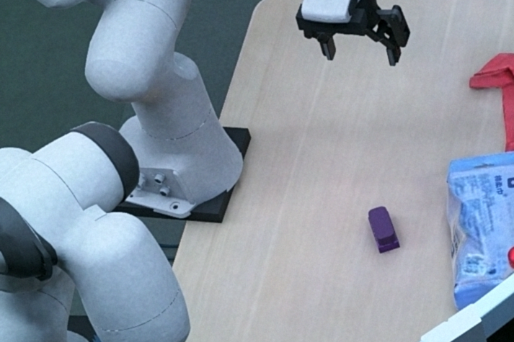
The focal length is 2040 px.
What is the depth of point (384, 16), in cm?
276.4
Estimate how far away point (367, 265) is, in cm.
301.2
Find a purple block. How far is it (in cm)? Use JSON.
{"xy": [385, 237], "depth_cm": 299.8}
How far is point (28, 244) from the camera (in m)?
2.27
